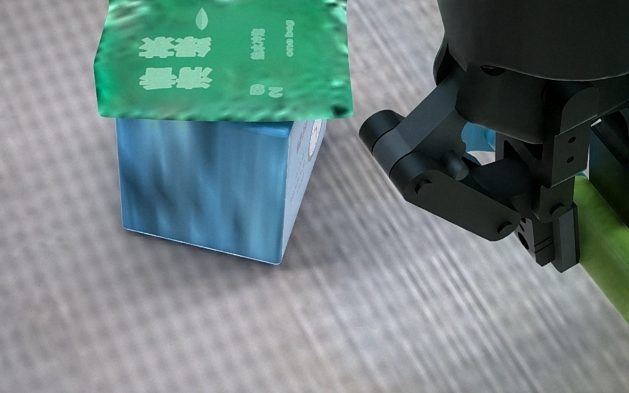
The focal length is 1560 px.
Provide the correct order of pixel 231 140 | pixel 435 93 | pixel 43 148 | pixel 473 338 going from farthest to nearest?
pixel 43 148 > pixel 473 338 > pixel 231 140 > pixel 435 93

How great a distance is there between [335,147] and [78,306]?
0.452 ft

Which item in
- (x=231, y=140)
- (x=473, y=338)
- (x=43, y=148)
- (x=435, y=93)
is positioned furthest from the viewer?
(x=43, y=148)

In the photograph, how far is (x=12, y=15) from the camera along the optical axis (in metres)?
0.73

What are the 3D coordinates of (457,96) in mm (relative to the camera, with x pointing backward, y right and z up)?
(-406, 37, 26)

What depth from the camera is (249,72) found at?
0.59 meters

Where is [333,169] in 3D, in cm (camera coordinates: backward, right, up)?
(-68.2, 0.8, 1.2)

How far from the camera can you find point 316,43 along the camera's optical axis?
603 mm

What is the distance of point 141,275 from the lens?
2.099ft

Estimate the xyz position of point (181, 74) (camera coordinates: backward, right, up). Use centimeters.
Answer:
(-58.9, -5.0, 4.6)

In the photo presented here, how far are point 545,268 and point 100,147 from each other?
0.655ft

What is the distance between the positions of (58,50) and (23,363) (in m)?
0.17

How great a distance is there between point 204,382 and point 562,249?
182 mm

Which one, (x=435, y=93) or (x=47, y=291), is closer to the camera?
(x=435, y=93)

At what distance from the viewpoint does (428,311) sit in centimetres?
63.6

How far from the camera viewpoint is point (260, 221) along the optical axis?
62.4cm

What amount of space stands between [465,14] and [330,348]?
0.27 meters

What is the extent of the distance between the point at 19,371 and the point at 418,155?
0.828 feet

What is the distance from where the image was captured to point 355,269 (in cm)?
64.8

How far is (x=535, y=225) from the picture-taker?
0.47 m

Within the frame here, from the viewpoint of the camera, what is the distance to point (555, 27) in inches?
14.31

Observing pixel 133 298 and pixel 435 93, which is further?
pixel 133 298

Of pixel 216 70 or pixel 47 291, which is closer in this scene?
pixel 216 70
